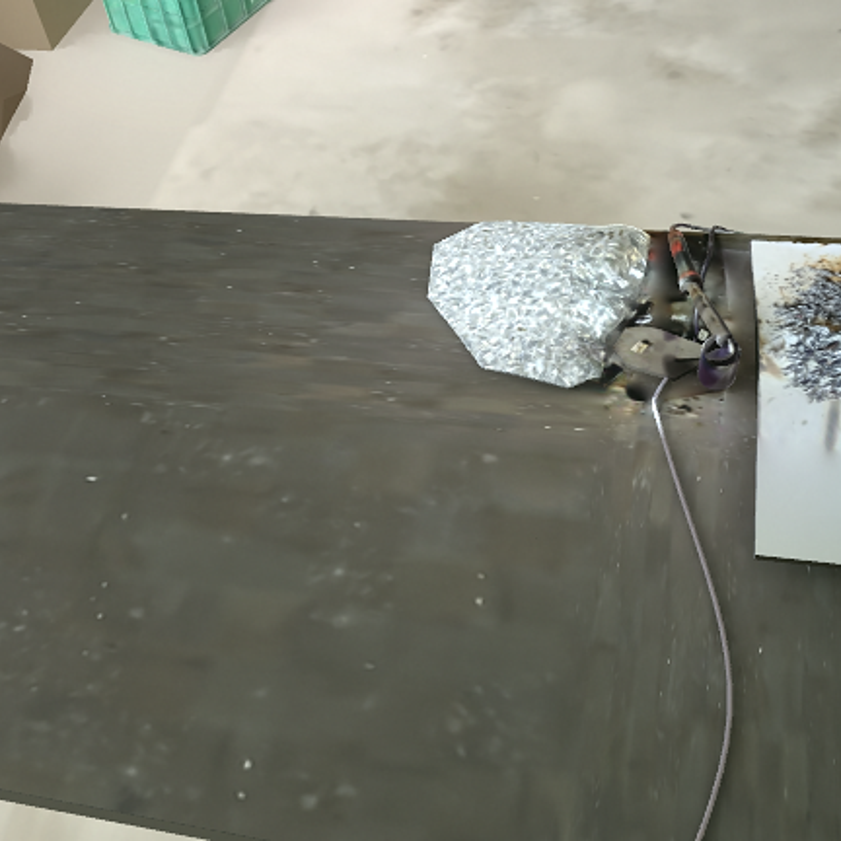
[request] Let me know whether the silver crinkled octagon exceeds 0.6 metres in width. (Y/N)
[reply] N
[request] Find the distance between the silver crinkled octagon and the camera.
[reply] approximately 1.51 metres
